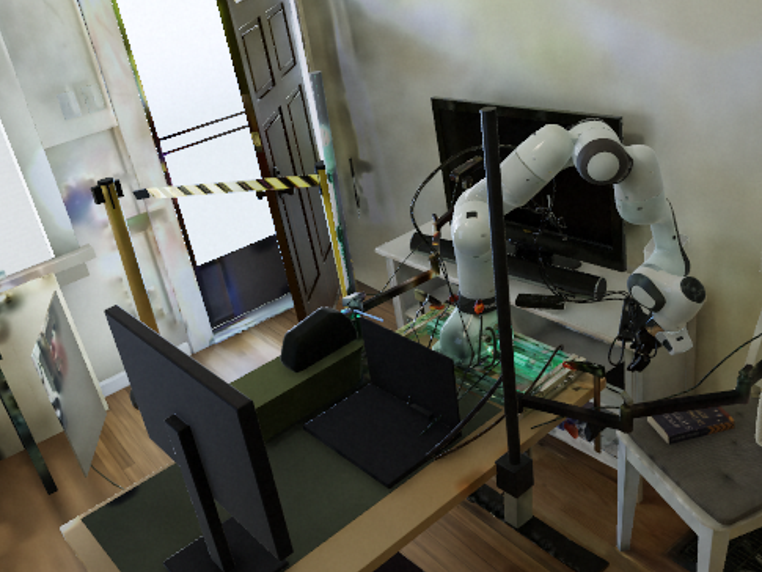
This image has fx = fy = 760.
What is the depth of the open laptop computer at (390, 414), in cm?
170.2
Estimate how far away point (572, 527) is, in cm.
245.3
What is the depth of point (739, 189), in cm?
215.9
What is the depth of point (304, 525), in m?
1.586
